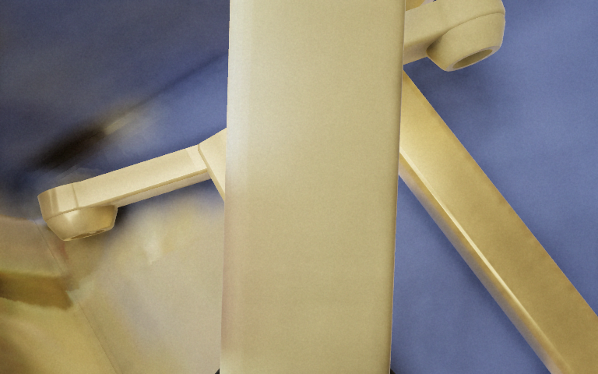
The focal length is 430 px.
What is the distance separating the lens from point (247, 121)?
0.08m

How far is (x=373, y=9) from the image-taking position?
0.247 ft

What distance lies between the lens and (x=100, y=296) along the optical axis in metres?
0.28

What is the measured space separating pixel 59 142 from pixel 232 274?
236mm

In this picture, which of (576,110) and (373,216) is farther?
(576,110)

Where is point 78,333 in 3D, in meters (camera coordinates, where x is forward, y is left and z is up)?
(0.262, 0.135, -0.089)

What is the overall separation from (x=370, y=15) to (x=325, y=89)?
0.01 metres

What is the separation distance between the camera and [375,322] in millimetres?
78

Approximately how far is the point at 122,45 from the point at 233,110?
16.2 cm

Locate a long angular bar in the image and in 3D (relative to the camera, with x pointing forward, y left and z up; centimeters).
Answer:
(462, 206), at (22.8, -8.7, -1.1)

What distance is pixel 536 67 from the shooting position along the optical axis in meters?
0.26

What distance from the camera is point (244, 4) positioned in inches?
2.97

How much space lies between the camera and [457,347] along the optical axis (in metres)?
0.26

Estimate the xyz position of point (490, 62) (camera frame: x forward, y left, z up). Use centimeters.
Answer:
(26.6, -11.9, 7.7)

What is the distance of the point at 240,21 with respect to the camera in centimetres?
7.6

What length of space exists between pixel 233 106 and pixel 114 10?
142 mm

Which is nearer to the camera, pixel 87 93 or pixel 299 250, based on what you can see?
pixel 299 250

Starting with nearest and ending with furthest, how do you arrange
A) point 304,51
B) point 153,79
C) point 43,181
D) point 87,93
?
point 304,51, point 87,93, point 153,79, point 43,181
